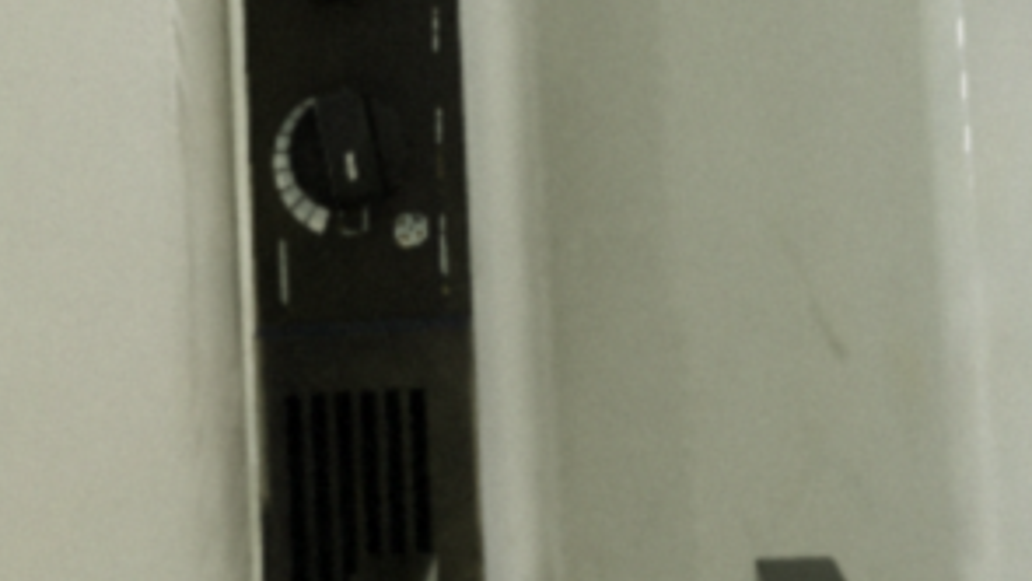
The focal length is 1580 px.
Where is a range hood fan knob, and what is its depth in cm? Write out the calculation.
Position in the image: (334, 134)
Opposite edges: (323, 202), (376, 98)
Size in the image = sqrt((376 - 323)^2 + (202 - 98)^2) = 117 px
Physical size: about 2.7 cm
Distance from the camera = focal length * physical size / size in the image = 1580 * 2.7 / 117 = 36.5 cm
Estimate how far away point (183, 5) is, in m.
0.381
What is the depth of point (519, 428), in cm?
37.1
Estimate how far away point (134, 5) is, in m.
0.378
